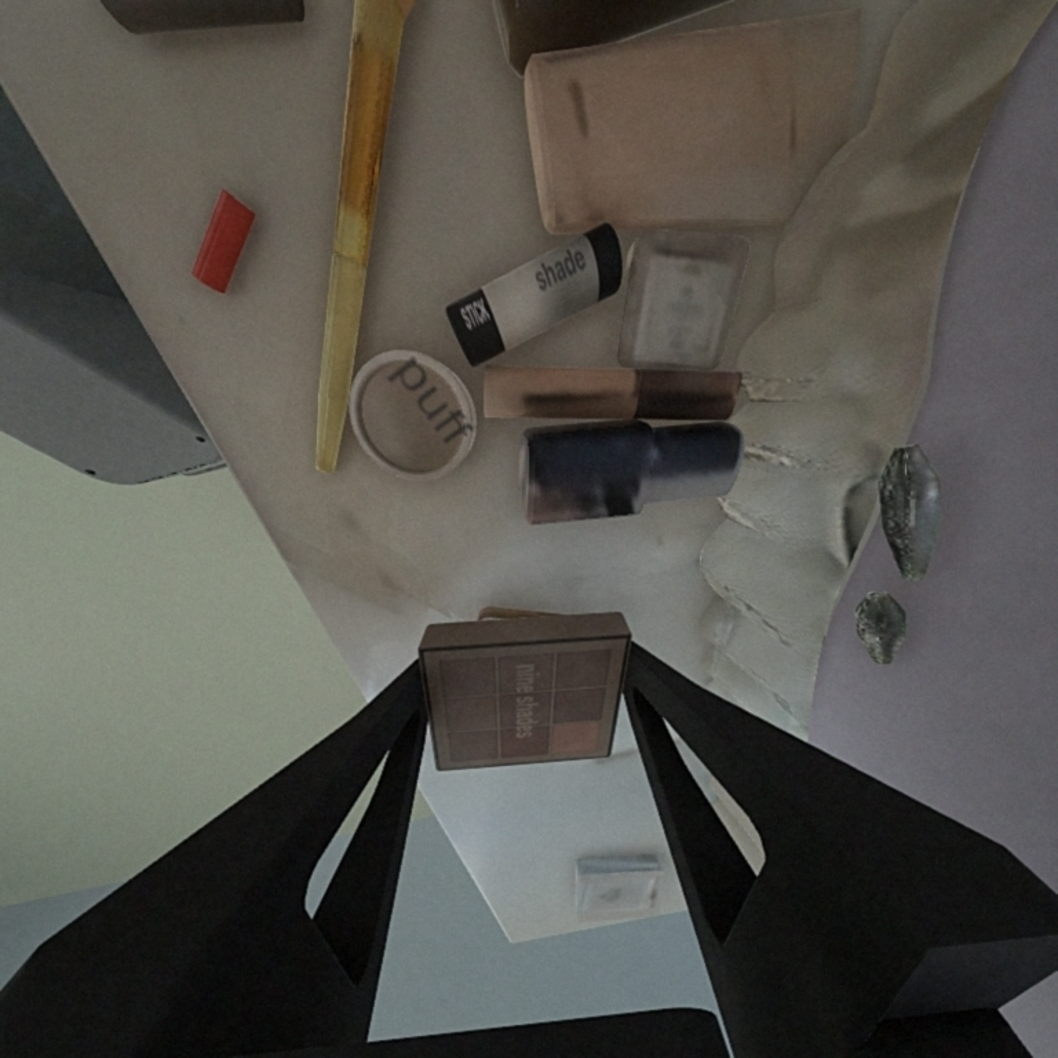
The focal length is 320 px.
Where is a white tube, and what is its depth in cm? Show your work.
Pixel: (575, 289)
Opposite edges: (494, 318), (621, 252)
Span in pixels = sqrt((621 - 494)**2 + (318 - 252)**2) = 143 px
Real span ~ 4.7 cm
Depth = focal length * real span / span in pixels = 320 * 4.7 / 143 = 10.5 cm
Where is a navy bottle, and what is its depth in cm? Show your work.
Pixel: (571, 471)
Opposite edges: (519, 477), (649, 465)
Span in pixels = sqrt((649 - 519)**2 + (477 - 465)**2) = 131 px
Real span ~ 5.4 cm
Depth = focal length * real span / span in pixels = 320 * 5.4 / 131 = 13.2 cm
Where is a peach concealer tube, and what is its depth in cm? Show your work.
Pixel: (520, 397)
Opposite edges: (483, 390), (639, 394)
Span in pixels = sqrt((639 - 483)**2 + (394 - 390)**2) = 156 px
Real span ~ 6.1 cm
Depth = focal length * real span / span in pixels = 320 * 6.1 / 156 = 12.5 cm
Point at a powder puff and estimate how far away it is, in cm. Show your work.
Pixel: (420, 415)
Opposite edges: (370, 455), (453, 373)
Span in pixels = sqrt((453 - 370)**2 + (455 - 373)**2) = 117 px
Real span ~ 4.7 cm
Depth = focal length * real span / span in pixels = 320 * 4.7 / 117 = 12.9 cm
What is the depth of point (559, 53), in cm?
9.3
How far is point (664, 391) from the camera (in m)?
0.13
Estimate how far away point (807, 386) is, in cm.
11.8
